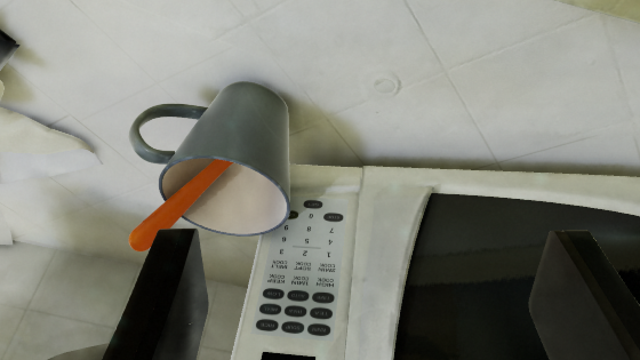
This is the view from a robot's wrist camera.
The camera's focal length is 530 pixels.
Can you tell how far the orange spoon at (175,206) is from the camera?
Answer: Approximately 0.406 meters.
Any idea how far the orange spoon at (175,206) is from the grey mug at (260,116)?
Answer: Approximately 0.095 meters.
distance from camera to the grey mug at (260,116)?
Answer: Approximately 0.406 meters.
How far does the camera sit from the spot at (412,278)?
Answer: Approximately 0.392 meters.
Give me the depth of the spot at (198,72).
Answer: Approximately 0.439 meters.
